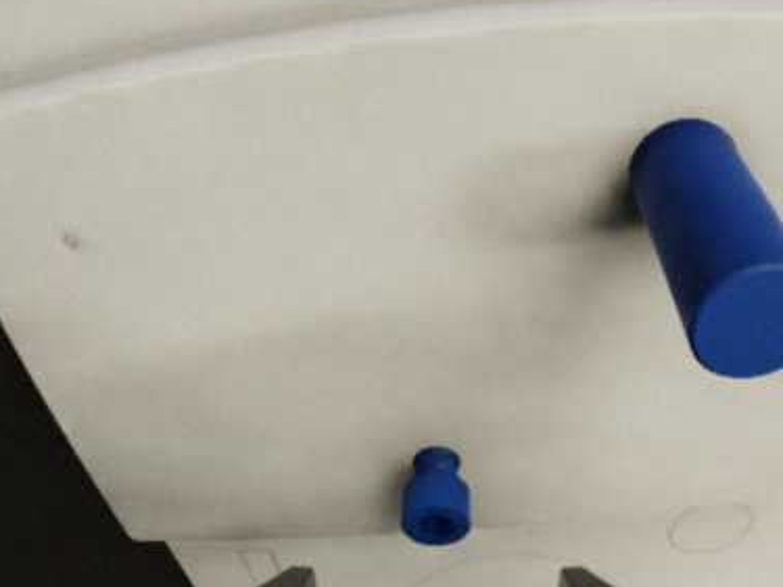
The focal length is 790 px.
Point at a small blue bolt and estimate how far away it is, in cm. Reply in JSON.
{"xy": [435, 485], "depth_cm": 13.8}
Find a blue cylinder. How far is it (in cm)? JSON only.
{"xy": [767, 320], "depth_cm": 8.1}
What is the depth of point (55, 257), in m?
0.119
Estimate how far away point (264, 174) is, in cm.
11.0
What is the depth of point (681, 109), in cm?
10.3
